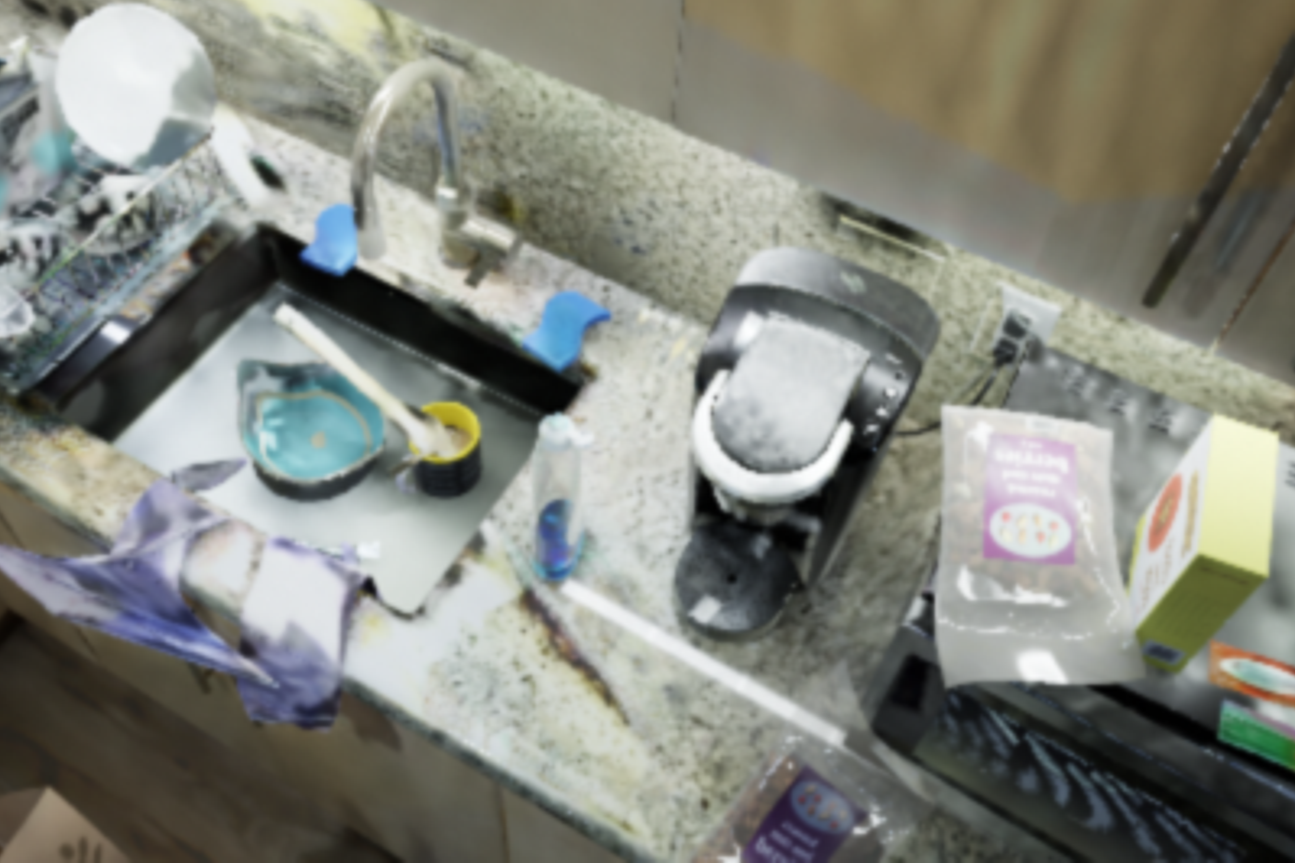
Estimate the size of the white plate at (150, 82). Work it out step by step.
Actual span ≈ 19.3 cm
Edges: (136, 6), (136, 165)
Span in pixels = 165 - 6 = 159 px
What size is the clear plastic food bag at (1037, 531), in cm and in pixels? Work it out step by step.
Actual span ≈ 22.4 cm
Edges: (1035, 415), (1040, 680)
Span in pixels = √((1040 - 1035)² + (680 - 415)²) = 265 px
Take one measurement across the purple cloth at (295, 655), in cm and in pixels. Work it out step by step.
Actual span ≈ 18.2 cm
Edges: (272, 723), (330, 557)
Span in pixels = √((330 - 272)² + (723 - 557)²) = 176 px
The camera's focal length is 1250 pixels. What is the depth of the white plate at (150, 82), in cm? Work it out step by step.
Depth = focal length × actual span / span in pixels = 1250 × 19.3 / 159 = 151.7 cm
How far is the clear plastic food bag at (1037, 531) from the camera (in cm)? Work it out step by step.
Depth = focal length × actual span / span in pixels = 1250 × 22.4 / 265 = 105.7 cm
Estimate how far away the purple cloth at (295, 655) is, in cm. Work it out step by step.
Depth = focal length × actual span / span in pixels = 1250 × 18.2 / 176 = 129.3 cm
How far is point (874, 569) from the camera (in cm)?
135.3
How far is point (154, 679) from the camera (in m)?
1.900
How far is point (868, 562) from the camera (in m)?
1.358
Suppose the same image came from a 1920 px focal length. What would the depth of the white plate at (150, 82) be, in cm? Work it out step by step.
Depth = focal length × actual span / span in pixels = 1920 × 19.3 / 159 = 233.1 cm
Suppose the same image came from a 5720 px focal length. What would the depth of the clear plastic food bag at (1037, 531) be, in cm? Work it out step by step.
Depth = focal length × actual span / span in pixels = 5720 × 22.4 / 265 = 483.5 cm
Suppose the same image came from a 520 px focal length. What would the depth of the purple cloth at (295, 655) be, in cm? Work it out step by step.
Depth = focal length × actual span / span in pixels = 520 × 18.2 / 176 = 53.8 cm
